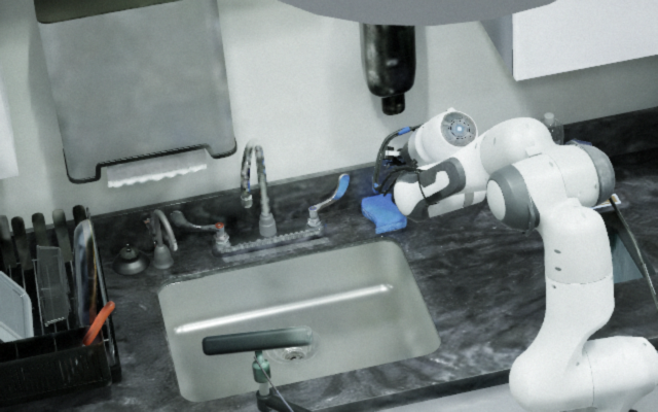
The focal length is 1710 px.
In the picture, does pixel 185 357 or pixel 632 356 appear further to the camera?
pixel 185 357

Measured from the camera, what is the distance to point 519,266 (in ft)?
11.717

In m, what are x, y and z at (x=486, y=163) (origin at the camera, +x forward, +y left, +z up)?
(2.945, -0.271, 0.073)

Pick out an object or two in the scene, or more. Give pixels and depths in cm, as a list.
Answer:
- faucet handle (340, 185): 369.4 cm
- blue sponge (392, 218): 369.6 cm
- cutlery holder (40, 374): 332.0 cm

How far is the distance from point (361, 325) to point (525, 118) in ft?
3.014

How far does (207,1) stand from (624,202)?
3.536 ft

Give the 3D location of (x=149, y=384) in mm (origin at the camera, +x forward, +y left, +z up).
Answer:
(3365, 352, -350)

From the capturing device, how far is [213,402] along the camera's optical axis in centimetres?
331.2

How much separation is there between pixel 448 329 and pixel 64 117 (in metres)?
0.867

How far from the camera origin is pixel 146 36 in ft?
10.538

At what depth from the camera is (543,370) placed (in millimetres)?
2839

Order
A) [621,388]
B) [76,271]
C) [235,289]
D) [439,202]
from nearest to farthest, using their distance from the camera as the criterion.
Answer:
[621,388] < [439,202] < [76,271] < [235,289]

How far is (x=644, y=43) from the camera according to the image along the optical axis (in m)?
3.306

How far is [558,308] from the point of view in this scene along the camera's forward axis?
2.810 metres

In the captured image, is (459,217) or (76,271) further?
(459,217)

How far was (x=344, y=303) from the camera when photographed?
12.258 ft

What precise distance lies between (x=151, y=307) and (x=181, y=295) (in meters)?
0.119

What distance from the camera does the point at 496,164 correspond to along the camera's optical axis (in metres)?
2.919
